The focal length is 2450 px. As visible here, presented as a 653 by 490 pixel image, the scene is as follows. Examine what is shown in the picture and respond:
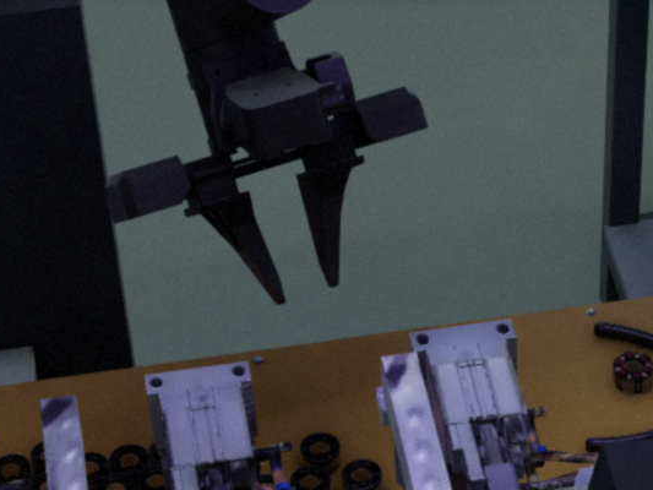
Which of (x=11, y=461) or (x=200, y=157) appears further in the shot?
(x=200, y=157)

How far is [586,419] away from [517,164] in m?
1.61

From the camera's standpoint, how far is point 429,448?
41.95 inches

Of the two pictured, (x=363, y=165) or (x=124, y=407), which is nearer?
(x=124, y=407)

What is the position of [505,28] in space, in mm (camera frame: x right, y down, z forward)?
(248, -300, 3390)

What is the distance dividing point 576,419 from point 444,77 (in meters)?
1.76

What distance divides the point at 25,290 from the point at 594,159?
1391mm

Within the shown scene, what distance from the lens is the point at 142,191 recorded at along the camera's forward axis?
1.39m

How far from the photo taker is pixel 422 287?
9.893 feet

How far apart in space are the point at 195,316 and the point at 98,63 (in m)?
0.53

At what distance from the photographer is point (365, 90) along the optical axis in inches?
130.14

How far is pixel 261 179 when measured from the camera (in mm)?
3180

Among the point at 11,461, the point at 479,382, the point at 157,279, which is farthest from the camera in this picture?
the point at 157,279

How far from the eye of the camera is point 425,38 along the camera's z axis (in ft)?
11.10

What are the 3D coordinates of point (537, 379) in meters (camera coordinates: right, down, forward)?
(0.139, 0.089, 1.615)

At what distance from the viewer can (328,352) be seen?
5.391ft

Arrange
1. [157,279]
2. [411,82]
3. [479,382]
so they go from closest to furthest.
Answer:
[479,382] < [157,279] < [411,82]

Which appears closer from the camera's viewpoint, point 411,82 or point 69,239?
point 69,239

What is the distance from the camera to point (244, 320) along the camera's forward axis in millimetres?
2988

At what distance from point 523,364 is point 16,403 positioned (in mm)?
338

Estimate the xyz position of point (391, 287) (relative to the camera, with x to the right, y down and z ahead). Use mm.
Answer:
(80, 52, 3018)

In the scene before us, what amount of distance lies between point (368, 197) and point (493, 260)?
19.9 centimetres

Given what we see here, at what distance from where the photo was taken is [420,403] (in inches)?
42.75
